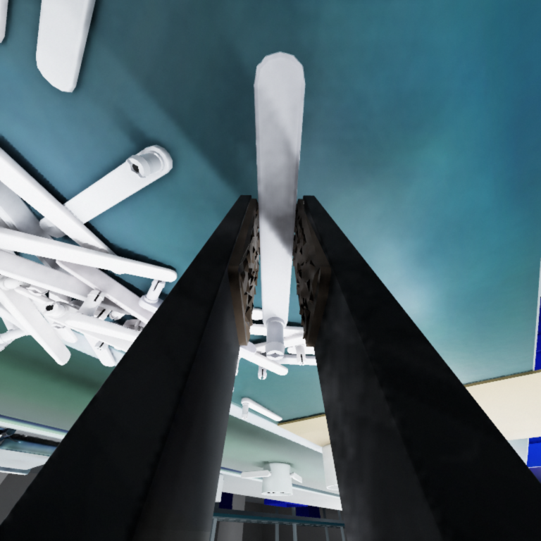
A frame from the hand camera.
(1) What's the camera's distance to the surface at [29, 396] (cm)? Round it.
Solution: 32 centimetres
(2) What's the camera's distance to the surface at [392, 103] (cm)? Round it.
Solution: 9 centimetres
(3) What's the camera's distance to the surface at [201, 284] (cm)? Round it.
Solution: 3 centimetres
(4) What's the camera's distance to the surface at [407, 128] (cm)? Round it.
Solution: 10 centimetres
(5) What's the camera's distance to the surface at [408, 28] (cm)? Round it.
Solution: 8 centimetres
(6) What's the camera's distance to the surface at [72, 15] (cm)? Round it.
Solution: 7 centimetres
